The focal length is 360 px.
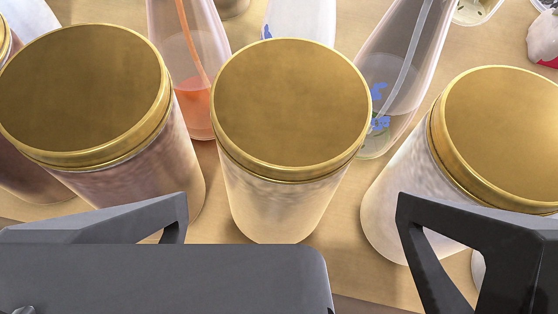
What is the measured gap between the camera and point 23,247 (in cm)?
7.0

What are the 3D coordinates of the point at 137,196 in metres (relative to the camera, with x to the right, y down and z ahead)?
(-0.091, 0.025, 0.229)

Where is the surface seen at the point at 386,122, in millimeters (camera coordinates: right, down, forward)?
(90, -29, 298)

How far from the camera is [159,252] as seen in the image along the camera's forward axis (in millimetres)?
69

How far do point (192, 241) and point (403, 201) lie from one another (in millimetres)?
231

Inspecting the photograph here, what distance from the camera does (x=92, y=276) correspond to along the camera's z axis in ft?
0.215

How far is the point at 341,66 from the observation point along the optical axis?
20.4 cm

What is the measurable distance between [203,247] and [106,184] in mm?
158

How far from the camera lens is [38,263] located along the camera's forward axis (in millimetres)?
68

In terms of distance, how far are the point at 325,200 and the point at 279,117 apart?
79mm

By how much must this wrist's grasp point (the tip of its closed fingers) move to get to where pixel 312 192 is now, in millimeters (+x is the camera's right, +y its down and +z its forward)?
(14, 0, 53)

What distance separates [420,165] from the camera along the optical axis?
215 millimetres

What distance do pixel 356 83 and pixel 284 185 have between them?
69 mm

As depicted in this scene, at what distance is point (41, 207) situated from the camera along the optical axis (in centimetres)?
33.2

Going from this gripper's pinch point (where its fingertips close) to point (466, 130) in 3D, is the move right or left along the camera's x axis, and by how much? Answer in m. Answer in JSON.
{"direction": "right", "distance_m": 0.093}

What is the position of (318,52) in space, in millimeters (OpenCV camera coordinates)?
(23, -61, 208)

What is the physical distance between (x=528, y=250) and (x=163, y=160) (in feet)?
0.624

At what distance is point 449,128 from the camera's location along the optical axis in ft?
0.622

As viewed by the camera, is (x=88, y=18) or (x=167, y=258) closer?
(x=167, y=258)

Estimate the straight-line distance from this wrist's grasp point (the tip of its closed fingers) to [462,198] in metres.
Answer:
0.106

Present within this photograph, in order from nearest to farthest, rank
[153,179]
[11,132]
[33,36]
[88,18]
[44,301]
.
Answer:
[44,301] < [11,132] < [153,179] < [33,36] < [88,18]

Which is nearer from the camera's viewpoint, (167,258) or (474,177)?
(167,258)

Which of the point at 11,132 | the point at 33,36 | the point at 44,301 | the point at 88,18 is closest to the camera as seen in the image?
the point at 44,301

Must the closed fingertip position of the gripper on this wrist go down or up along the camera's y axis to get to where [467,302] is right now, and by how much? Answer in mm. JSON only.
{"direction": "down", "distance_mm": 27}

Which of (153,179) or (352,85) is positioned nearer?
(352,85)

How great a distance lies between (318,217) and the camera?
0.915ft

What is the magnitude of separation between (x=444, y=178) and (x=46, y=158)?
0.207 metres
